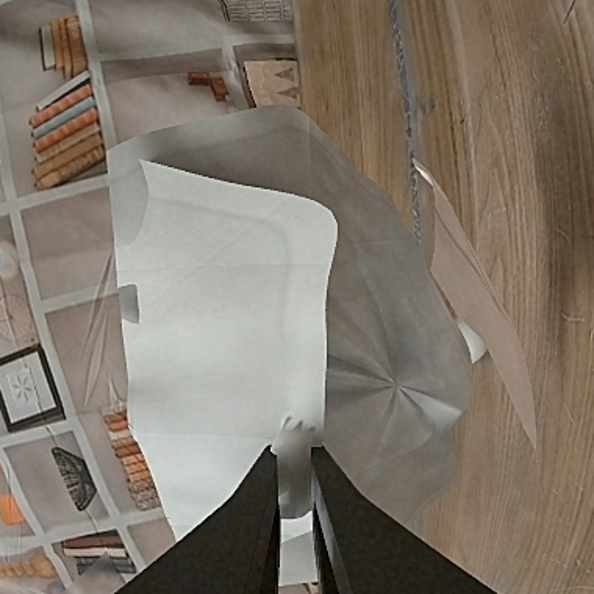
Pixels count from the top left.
- depth margin pixel (541, 486) over pixel (546, 38) (millimetres): 56
- spatial distance pixel (133, 480) to pixel (569, 180) (millimetres): 663
- pixel (569, 180) or pixel (497, 576) nearer camera: pixel (569, 180)
